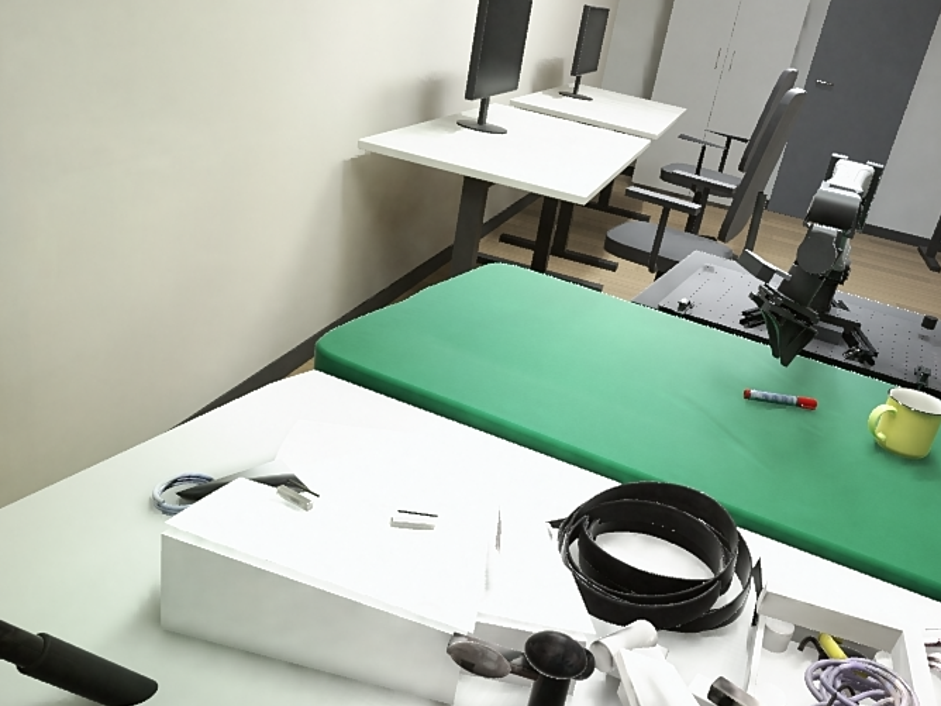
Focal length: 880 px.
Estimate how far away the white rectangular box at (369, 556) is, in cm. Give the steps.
Actual size ~ 39.1 cm
Edges: (186, 508), (587, 613)
Size in the image = sqrt((587 - 186)**2 + (613 - 508)**2) = 415 px
Depth = focal length * actual size / size in the image = 880 * 39.1 / 415 = 82.9 cm
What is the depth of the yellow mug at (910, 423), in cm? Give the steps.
Actual size ~ 10.3 cm
Edges: (877, 407), (935, 436)
Size in the image = sqrt((935 - 877)**2 + (436 - 407)**2) = 65 px
Depth = focal length * actual size / size in the image = 880 * 10.3 / 65 = 139.4 cm
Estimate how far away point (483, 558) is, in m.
0.912
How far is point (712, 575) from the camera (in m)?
1.041
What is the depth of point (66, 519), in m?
0.918
